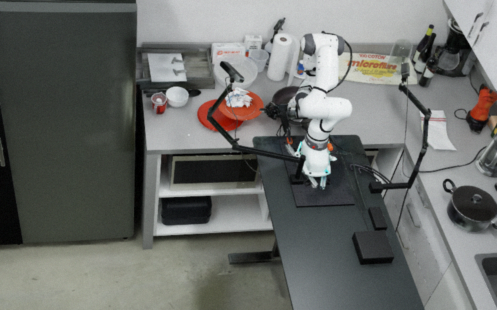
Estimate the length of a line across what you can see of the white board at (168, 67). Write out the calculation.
Real size ≈ 20.2 cm
Edge pixels: (149, 67), (183, 67)
Size in pixels = 183 - 149 = 34 px
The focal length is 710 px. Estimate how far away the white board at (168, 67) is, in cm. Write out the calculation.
Depth = focal length * real size / size in pixels = 710 * 20.2 / 34 = 421.8 cm
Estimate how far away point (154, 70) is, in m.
4.144
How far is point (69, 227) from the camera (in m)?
4.255
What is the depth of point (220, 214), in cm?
459.1
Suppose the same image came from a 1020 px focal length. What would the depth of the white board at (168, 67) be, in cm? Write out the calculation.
Depth = focal length * real size / size in pixels = 1020 * 20.2 / 34 = 606.0 cm
